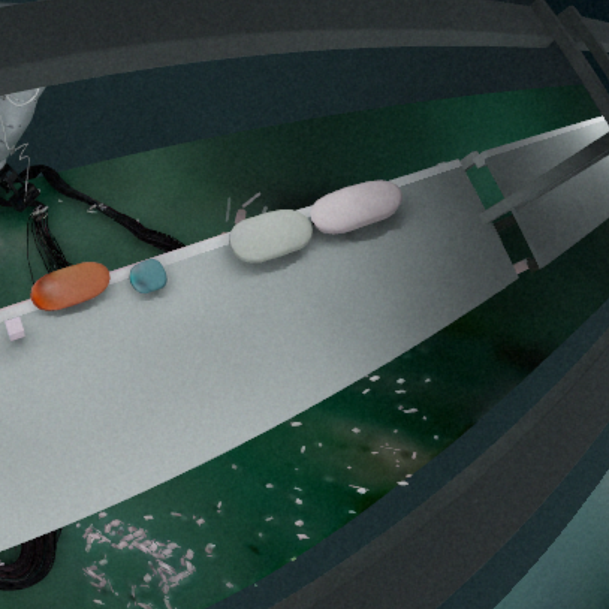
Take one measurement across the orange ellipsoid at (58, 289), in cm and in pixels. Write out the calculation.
True span: about 12.3 cm
Opposite edges: (31, 299), (109, 273)
Apparent span = sqrt((109 - 31)^2 + (299 - 273)^2) = 82 px
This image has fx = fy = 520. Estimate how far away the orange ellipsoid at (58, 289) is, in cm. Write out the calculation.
Depth = focal length * true span / apparent span = 520 * 12.3 / 82 = 78.0 cm
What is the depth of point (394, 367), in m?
1.464
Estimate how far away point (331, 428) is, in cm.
132.7
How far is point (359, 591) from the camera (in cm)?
34.1
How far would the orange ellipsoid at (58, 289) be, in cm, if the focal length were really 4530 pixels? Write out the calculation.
Depth = focal length * true span / apparent span = 4530 * 12.3 / 82 = 679.5 cm
